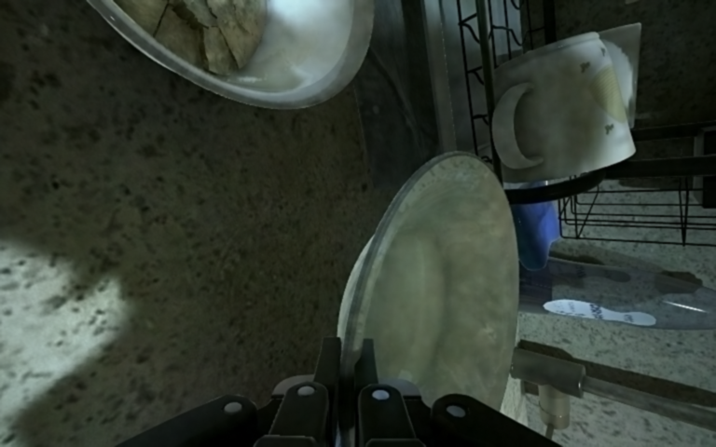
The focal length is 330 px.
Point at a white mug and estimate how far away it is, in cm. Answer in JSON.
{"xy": [583, 101], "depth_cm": 24.9}
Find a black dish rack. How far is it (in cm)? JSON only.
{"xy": [651, 169], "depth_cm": 26.6}
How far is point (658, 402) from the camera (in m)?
0.461
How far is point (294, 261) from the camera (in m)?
0.226
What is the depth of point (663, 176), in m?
0.265
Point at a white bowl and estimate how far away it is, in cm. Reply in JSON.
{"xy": [294, 47], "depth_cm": 18.5}
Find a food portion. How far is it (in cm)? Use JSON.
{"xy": [221, 61], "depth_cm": 16.5}
